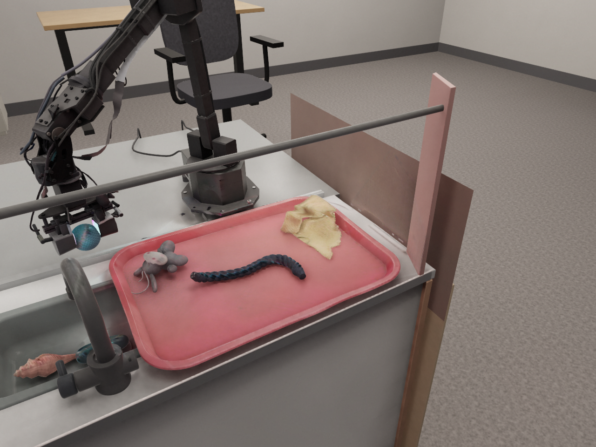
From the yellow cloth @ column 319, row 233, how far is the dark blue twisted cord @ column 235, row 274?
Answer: 0.181 m
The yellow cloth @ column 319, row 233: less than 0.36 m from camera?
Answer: no
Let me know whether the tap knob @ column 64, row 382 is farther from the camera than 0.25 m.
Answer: yes
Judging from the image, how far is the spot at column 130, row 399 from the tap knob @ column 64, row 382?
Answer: 0.076 m
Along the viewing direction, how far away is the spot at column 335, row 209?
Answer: 0.821 m
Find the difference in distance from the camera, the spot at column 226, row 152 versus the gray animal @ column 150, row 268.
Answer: 0.128 m
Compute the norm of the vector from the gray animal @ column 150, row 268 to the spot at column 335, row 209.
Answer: 0.332 m
